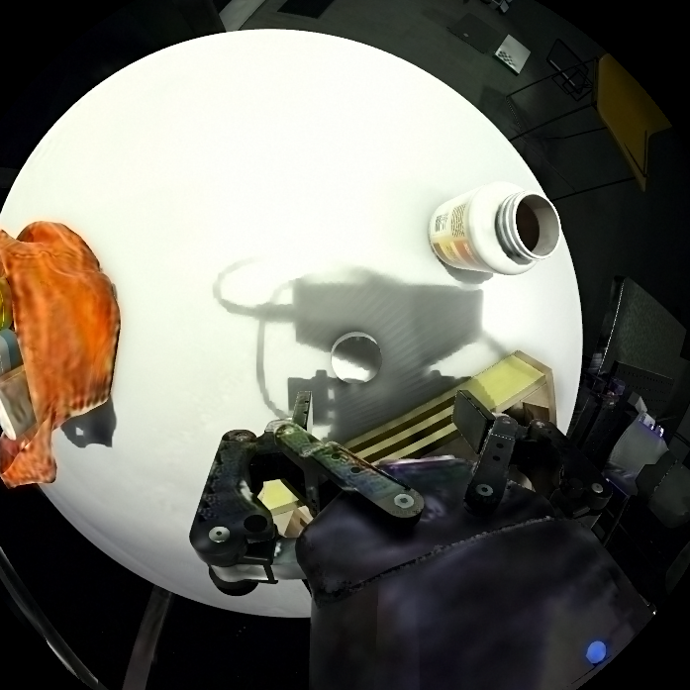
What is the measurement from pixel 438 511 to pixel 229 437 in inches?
3.15

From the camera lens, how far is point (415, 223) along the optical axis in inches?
7.79

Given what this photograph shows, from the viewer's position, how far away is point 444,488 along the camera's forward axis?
7.9cm

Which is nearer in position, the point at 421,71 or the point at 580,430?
the point at 421,71

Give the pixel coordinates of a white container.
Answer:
(502, 240)

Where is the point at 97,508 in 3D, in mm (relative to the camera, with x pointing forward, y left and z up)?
(272, 396, -257)

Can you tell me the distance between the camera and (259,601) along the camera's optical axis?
35.5 cm

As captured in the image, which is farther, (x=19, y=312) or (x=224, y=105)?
(x=224, y=105)

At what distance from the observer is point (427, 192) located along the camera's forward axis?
0.627ft

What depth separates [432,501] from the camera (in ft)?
0.242

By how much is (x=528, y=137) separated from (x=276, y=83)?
1717 millimetres

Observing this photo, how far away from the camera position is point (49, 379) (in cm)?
13.3

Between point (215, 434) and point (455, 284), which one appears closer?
point (455, 284)

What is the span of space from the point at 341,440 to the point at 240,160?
251 mm

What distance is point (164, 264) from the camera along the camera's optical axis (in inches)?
7.55

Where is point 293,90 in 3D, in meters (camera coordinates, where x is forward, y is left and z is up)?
(0.158, 0.038, 0.203)

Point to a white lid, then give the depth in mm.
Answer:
(351, 347), 212 mm

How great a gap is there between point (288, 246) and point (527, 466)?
205 millimetres

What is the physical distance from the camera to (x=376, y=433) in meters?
0.237
